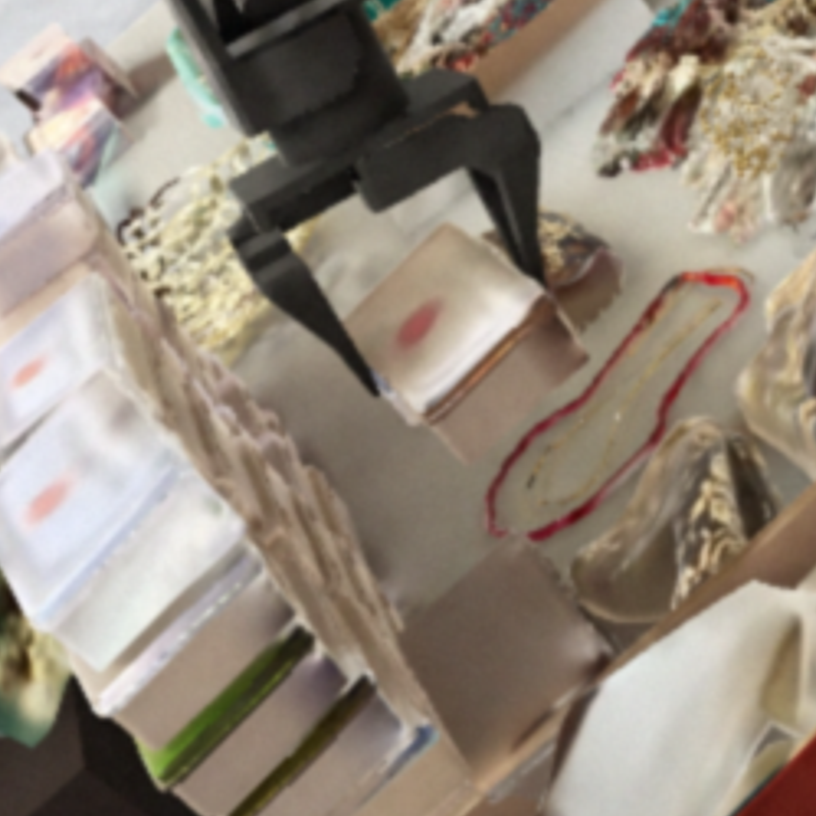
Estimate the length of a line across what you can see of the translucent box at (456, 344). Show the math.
Physical span ≈ 6.8 cm
Opposite edges: (400, 399), (527, 278)
Apparent span = √((527 − 400)² + (399 − 278)²) = 175 px
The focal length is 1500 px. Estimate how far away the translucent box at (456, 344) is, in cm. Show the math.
Depth = focal length × physical span / apparent span = 1500 × 6.8 / 175 = 58.3 cm
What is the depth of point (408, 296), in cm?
63.4
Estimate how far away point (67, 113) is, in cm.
167.1
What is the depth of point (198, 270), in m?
1.223
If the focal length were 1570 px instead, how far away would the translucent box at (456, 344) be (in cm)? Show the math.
Depth = focal length × physical span / apparent span = 1570 × 6.8 / 175 = 61.0 cm
